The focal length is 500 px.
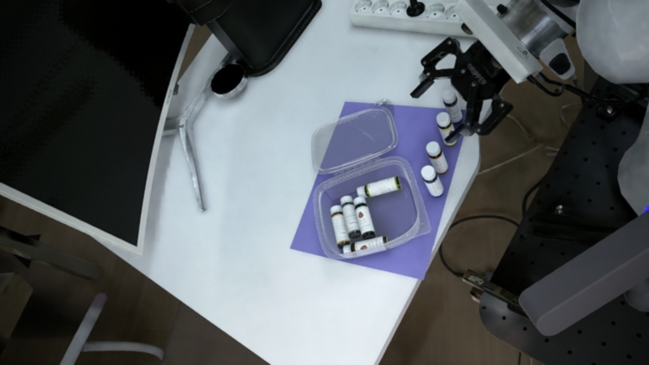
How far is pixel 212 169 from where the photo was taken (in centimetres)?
110.4

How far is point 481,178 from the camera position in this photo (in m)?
1.645

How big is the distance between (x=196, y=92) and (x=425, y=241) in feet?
2.316

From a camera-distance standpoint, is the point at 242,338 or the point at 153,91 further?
the point at 153,91

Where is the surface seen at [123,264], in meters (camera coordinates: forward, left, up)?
(2.093, 0.836, -0.341)

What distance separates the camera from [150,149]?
102.6 centimetres

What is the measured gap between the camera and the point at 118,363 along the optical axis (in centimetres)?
187.9

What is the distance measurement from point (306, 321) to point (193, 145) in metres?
0.512

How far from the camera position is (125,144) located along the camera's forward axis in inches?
37.93

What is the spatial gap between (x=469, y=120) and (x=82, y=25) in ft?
2.281

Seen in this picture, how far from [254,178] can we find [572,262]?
0.722 meters

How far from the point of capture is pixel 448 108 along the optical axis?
2.872 feet

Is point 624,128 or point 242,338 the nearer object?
point 624,128

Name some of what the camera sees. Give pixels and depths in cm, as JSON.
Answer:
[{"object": "clear plastic container", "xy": [351, 145], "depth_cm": 95.0}, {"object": "white bottle", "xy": [337, 220], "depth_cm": 89.1}]

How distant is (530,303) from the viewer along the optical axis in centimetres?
41.9

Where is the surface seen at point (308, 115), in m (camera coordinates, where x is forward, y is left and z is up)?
(1.065, 0.034, 0.141)

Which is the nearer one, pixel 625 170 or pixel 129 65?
pixel 625 170

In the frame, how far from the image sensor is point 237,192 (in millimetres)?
1046
